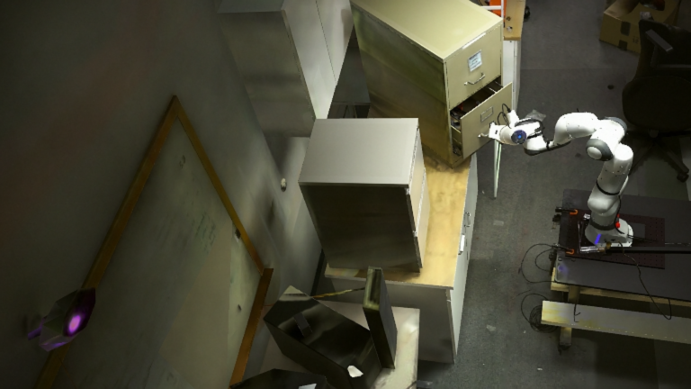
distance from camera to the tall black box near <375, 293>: 8.9 feet
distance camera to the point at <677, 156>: 14.3 feet
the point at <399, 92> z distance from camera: 11.7 feet
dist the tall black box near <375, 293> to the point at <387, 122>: 2.5 feet
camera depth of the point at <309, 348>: 9.4 feet
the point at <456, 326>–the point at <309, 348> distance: 3.6 feet
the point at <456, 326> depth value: 12.0 feet
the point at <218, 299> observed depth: 9.4 feet
